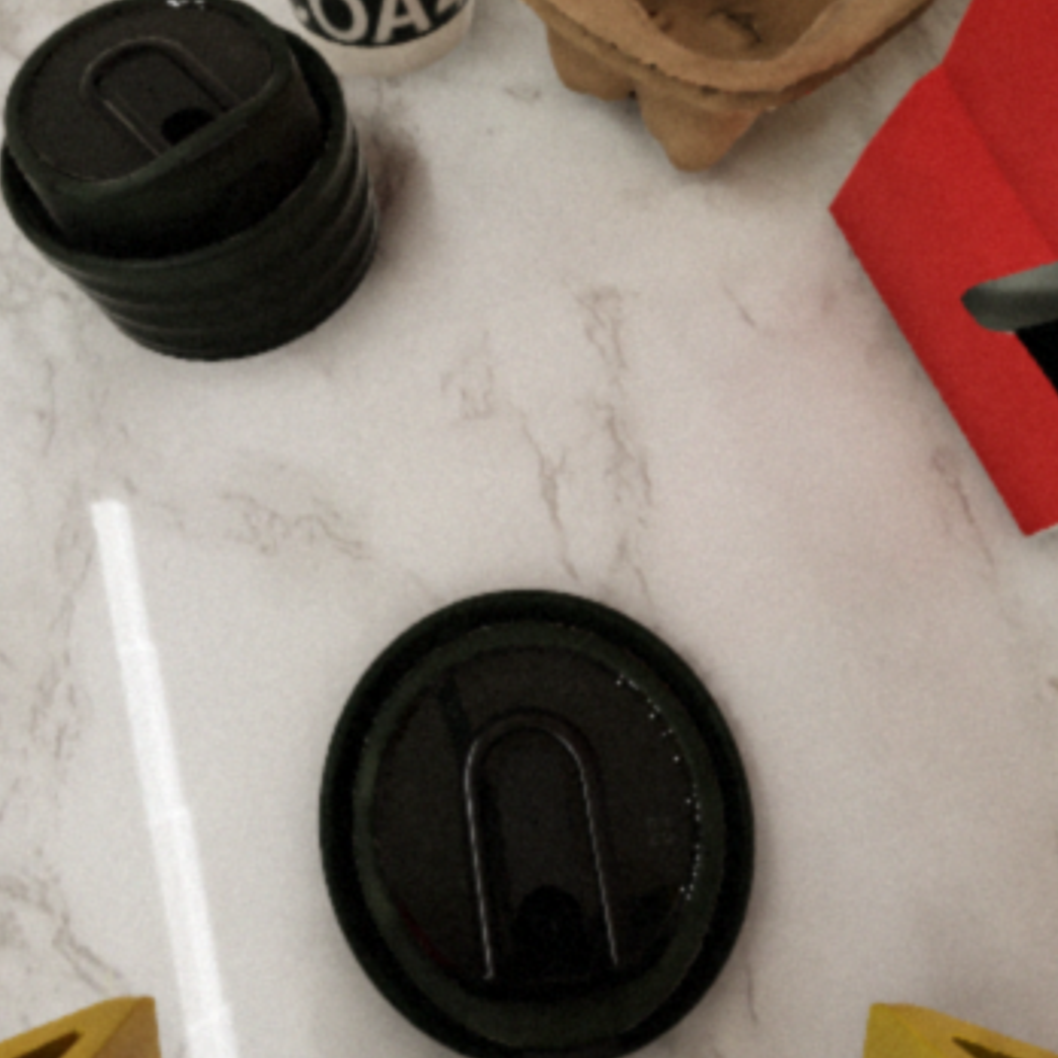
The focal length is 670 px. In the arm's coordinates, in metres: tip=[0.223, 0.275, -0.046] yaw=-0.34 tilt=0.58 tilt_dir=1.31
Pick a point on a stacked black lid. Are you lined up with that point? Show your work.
Stacked black lid: pixel (229, 95)
Spot straight below the gripper: (509, 942)
Error right in the image: about -0.062 m
Error up in the image: about 0.175 m
Image right, in the arm's axes = (cos(yaw), sin(yaw)) = (cos(-0.34), sin(-0.34)) = (0.943, -0.333)
Image up, in the arm's axes = (-sin(yaw), cos(yaw)) = (0.333, 0.943)
Move = error right * image right + error up * image up = -0.062 * (0.943, -0.333) + 0.175 * (0.333, 0.943) = (0.000, 0.186) m
Target = tip + move = (0.223, 0.275) + (0.000, 0.186) = (0.223, 0.461) m
Distance to move = sqrt(0.000^2 + 0.186^2) = 0.186 m
Lined up (within 0.02 m)? 0.186 >= 0.02, so no
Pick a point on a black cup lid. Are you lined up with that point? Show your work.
Black cup lid: pixel (521, 828)
Spot straight below the gripper: (509, 942)
Error right in the image: about 0.002 m
Error up in the image: about 0.019 m
Image right, in the arm's axes = (cos(yaw), sin(yaw)) = (cos(-0.34), sin(-0.34)) = (0.943, -0.333)
Image up, in the arm's axes = (-sin(yaw), cos(yaw)) = (0.333, 0.943)
Move = error right * image right + error up * image up = 0.002 * (0.943, -0.333) + 0.019 * (0.333, 0.943) = (0.008, 0.017) m
Target = tip + move = (0.223, 0.275) + (0.008, 0.017) = (0.231, 0.292) m
Distance to move = sqrt(0.008^2 + 0.017^2) = 0.019 m
Lined up (within 0.02 m)? 0.019 < 0.02, so yes
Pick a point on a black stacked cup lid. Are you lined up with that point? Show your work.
Black stacked cup lid: pixel (229, 348)
Spot straight below the gripper: (509, 942)
Error right in the image: about -0.075 m
Error up in the image: about 0.136 m
Image right, in the arm's axes = (cos(yaw), sin(yaw)) = (cos(-0.34), sin(-0.34)) = (0.943, -0.333)
Image up, in the arm's axes = (-sin(yaw), cos(yaw)) = (0.333, 0.943)
Move = error right * image right + error up * image up = -0.075 * (0.943, -0.333) + 0.136 * (0.333, 0.943) = (-0.025, 0.153) m
Target = tip + move = (0.223, 0.275) + (-0.025, 0.153) = (0.198, 0.428) m
Distance to move = sqrt((-0.025)^2 + 0.153^2) = 0.155 m
Lined up (within 0.02 m)? 0.155 >= 0.02, so no
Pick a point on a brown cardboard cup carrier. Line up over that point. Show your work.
Brown cardboard cup carrier: pixel (667, 110)
Spot straight below the gripper: (509, 942)
Error right in the image: about 0.048 m
Error up in the image: about 0.196 m
Image right, in the arm's axes = (cos(yaw), sin(yaw)) = (cos(-0.34), sin(-0.34)) = (0.943, -0.333)
Image up, in the arm's axes = (-sin(yaw), cos(yaw)) = (0.333, 0.943)
Move = error right * image right + error up * image up = 0.048 * (0.943, -0.333) + 0.196 * (0.333, 0.943) = (0.111, 0.169) m
Target = tip + move = (0.223, 0.275) + (0.111, 0.169) = (0.334, 0.444) m
Distance to move = sqrt(0.111^2 + 0.169^2) = 0.202 m
Lined up before the move (within 0.02 m)? 0.202 >= 0.02, so no
